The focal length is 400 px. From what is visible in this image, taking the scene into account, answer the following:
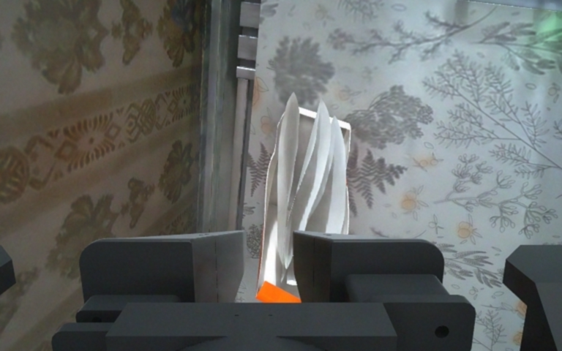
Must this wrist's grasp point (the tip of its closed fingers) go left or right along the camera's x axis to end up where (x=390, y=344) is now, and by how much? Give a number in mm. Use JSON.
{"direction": "right", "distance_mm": 23}

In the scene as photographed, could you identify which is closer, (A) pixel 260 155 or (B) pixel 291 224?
(B) pixel 291 224

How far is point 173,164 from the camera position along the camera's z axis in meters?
0.40

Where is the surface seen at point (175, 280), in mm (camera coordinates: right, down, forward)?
(-27, 27, 102)

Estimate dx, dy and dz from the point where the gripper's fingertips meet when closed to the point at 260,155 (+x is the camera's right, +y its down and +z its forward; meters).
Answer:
(-0.016, -0.048, 0.230)

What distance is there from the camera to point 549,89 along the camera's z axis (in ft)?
1.04

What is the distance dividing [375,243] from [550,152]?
0.31 m

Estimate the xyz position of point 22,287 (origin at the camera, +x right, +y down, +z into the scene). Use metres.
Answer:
(-0.157, 0.068, 0.241)

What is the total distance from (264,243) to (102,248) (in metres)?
0.27

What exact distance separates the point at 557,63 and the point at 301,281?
29.5cm

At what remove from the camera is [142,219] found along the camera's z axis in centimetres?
36.3

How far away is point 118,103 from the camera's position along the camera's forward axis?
29.5 cm

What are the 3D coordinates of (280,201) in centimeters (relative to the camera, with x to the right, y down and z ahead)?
(0.0, 2.1, 32.2)

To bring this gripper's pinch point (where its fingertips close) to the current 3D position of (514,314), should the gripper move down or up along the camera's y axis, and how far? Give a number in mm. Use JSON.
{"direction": "down", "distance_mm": 111}

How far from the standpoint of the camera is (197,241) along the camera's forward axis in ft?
0.34

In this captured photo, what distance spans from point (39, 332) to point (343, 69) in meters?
0.31

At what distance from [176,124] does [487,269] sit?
0.33m

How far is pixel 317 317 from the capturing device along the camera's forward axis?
0.07m

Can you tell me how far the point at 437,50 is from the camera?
328 mm

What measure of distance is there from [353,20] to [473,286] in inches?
11.05

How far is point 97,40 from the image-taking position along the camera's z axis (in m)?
0.26

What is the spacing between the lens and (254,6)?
0.37 meters

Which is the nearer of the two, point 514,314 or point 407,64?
point 407,64

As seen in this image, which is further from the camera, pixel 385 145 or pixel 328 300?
pixel 385 145

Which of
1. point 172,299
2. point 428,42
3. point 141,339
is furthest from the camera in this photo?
point 428,42

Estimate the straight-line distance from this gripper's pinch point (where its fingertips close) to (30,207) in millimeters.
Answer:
155

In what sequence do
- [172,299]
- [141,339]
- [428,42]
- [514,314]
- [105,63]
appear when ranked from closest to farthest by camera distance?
1. [141,339]
2. [172,299]
3. [105,63]
4. [428,42]
5. [514,314]
